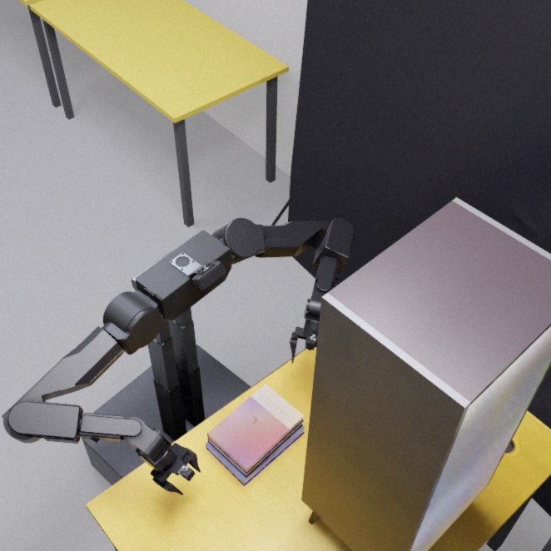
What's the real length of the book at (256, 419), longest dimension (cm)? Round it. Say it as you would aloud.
Twenty-four centimetres
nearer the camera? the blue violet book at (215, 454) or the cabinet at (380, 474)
The cabinet
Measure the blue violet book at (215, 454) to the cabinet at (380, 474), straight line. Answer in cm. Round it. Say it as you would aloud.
Seventy-four centimetres
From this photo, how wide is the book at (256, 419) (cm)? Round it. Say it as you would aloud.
Sixteen centimetres
